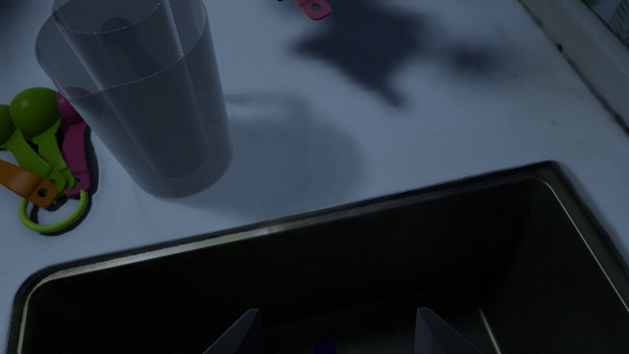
pixel <234, 328>-pixel <453, 298> closer to camera: pixel <234, 328>
relative depth pixel <404, 334> wrt pixel <467, 200> (cm): 13.3
farther from viewpoint pixel <480, 292> vs pixel <28, 137>: pixel <480, 292>
pixel <444, 295> depth estimate (cm): 49.0
